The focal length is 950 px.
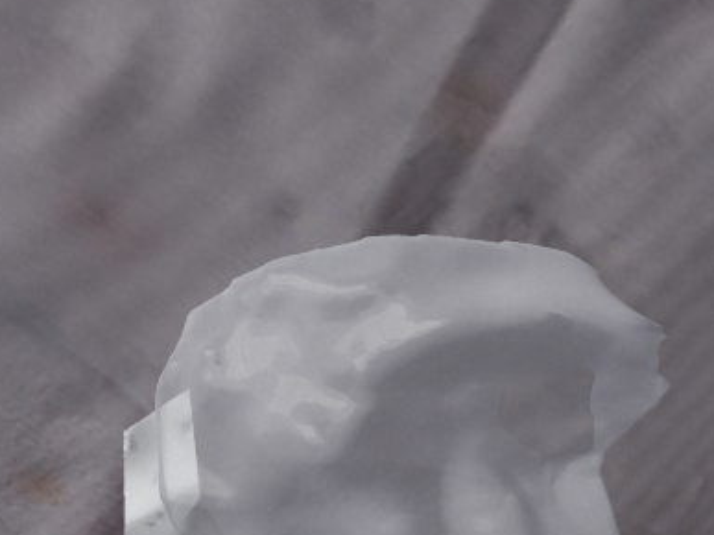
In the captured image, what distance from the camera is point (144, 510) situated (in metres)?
0.123

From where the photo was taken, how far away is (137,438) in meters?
0.126

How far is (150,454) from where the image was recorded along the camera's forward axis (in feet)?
0.410

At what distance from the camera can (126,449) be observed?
12.6cm

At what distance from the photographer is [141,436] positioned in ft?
0.414

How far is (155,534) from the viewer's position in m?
0.121

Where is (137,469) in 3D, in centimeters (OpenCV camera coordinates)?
(-2.9, 2.7, 12.5)

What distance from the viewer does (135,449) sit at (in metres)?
0.126

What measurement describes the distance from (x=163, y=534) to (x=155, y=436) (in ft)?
0.042

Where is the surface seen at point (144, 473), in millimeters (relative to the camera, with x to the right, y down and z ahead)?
(-27, 27, 124)

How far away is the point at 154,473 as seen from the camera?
4.88 inches
